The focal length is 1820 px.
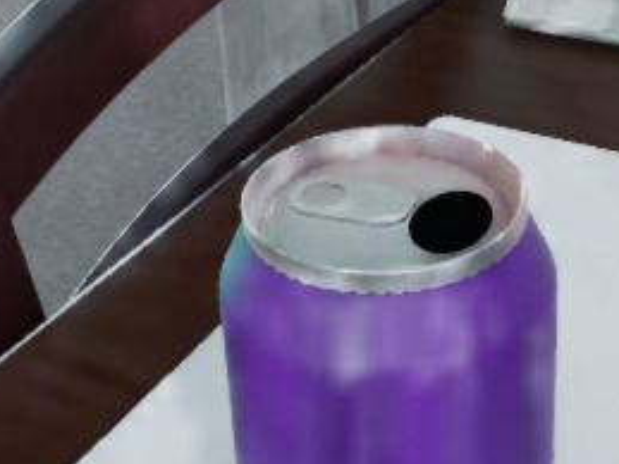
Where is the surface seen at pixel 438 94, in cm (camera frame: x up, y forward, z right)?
(4.9, 65.8, 4.6)

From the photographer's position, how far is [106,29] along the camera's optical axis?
24.87 inches

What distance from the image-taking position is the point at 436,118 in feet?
2.109

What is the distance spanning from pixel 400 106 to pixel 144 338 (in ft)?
0.522

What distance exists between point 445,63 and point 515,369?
349mm

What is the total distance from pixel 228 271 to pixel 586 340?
0.186 meters

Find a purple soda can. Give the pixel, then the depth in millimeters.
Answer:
[340,374], 332 millimeters

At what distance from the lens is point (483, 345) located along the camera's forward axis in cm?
33.3

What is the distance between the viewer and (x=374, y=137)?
371 millimetres

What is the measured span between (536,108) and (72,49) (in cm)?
16.4

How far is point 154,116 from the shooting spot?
2259 mm

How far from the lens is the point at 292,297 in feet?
1.096

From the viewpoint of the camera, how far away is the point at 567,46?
0.684m

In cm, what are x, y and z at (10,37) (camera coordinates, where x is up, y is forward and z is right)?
(6.5, 60.1, -9.9)

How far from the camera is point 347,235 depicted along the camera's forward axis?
1.127 ft
